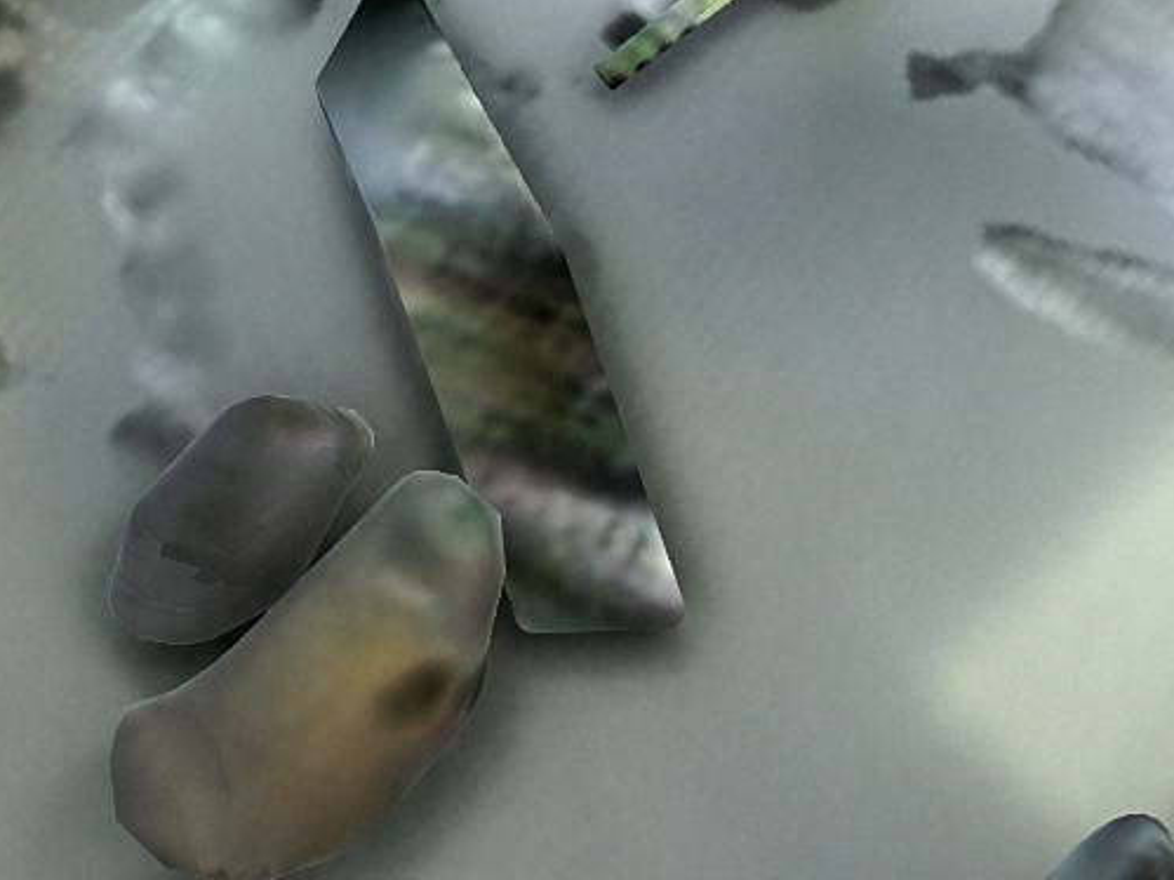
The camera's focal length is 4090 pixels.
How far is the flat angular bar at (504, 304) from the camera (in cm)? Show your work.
Physical size ≈ 3.1 cm
Endpoints: (405, 340), (571, 280)
Apparent size = √((571 - 405)² + (340 - 280)²) = 177 px
Depth = focal length × physical size / apparent size = 4090 × 3.1 / 177 = 71.6 cm
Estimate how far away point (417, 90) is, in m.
0.729
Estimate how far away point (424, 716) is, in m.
0.652
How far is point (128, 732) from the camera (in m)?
0.640
